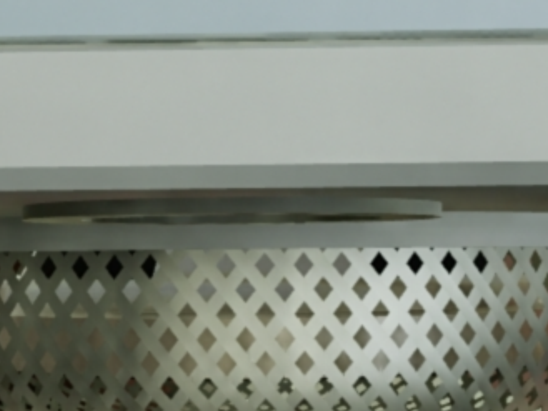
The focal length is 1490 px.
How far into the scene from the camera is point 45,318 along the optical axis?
0.15 metres

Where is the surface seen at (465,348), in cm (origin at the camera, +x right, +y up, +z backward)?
(1.7, -1.3, -13.3)

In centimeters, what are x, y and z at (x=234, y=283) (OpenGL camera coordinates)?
(-0.3, -0.7, -12.9)

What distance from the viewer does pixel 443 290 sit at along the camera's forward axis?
0.13 meters

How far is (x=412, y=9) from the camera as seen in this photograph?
8.1 centimetres

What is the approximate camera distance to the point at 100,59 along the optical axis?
8.1 centimetres

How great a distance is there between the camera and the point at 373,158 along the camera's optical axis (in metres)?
0.08

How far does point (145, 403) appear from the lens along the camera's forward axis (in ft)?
0.43

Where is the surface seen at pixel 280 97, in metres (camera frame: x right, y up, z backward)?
(0.000, 0.006, -0.081)

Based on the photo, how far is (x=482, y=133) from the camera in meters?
0.08

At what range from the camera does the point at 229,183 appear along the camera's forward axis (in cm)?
8.2

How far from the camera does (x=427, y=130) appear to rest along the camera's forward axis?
3.16 inches
